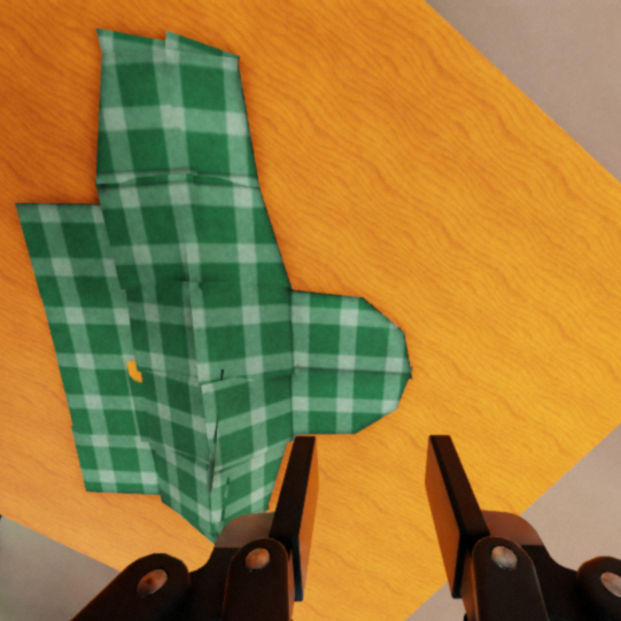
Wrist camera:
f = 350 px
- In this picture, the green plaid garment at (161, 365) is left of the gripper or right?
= left
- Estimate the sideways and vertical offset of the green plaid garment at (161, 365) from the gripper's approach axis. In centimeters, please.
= left 16.3, then down 3.6
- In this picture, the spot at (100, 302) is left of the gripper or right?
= left
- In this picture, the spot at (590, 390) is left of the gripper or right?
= right
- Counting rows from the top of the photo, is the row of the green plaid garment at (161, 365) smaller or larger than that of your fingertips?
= smaller
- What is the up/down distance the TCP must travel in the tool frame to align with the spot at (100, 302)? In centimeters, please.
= up 1.2
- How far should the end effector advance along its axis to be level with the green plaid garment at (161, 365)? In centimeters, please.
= 15.8
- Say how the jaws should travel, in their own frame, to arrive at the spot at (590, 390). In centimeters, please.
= right 20.2, then down 7.0, then forward 17.9
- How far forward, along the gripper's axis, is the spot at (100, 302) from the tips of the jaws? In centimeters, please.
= 17.3
